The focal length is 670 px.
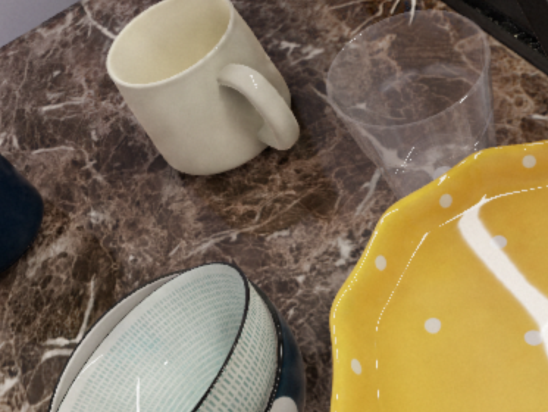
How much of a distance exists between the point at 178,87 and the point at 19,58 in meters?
0.33

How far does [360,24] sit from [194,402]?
0.31m

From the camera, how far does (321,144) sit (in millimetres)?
446

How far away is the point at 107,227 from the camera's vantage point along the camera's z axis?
1.578 feet

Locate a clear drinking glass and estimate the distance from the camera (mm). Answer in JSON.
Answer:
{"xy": [404, 84], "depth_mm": 373}

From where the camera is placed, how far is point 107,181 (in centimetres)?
51.1

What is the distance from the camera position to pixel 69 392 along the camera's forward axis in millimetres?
331

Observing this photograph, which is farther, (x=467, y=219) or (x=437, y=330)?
(x=467, y=219)

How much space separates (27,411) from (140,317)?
0.12 metres

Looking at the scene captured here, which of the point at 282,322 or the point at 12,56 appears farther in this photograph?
the point at 12,56

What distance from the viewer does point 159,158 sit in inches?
19.84

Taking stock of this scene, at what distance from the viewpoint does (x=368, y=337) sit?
27.1cm

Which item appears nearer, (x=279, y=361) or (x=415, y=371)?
(x=415, y=371)

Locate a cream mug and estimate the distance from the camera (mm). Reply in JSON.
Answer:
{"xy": [182, 62], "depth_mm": 503}

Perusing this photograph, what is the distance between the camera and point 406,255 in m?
0.29

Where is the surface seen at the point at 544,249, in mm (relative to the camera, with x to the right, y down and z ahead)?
(115, 19, 270)

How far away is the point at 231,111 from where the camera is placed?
0.43 metres

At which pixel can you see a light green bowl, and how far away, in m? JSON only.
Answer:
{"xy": [150, 371], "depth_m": 0.347}

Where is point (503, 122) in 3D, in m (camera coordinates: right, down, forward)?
(0.141, -0.051, 0.394)

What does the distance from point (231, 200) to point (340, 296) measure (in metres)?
0.19
